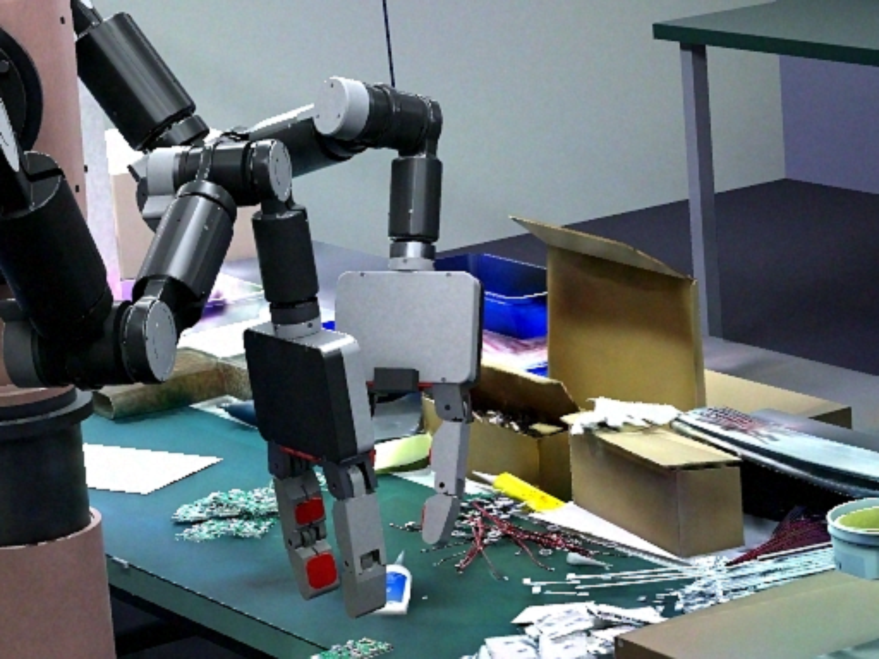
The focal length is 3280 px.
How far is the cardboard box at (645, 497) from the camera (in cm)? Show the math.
Real size ≈ 11.5 cm
Opposite edges: (632, 533), (671, 432)
Apparent size = √((671 − 632)² + (533 − 432)²) = 108 px
Distance from the camera = focal length × real size / apparent size = 3280 × 11.5 / 108 = 349.3 cm
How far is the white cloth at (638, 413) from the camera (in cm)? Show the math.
Real size ≈ 11.1 cm
Opposite edges: (578, 417), (679, 411)
Apparent size = √((679 − 578)² + (417 − 411)²) = 101 px
Distance from the camera = focal length × real size / apparent size = 3280 × 11.1 / 101 = 360.5 cm
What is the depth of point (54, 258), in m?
2.729
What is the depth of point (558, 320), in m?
3.711
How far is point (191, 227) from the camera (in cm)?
290.1
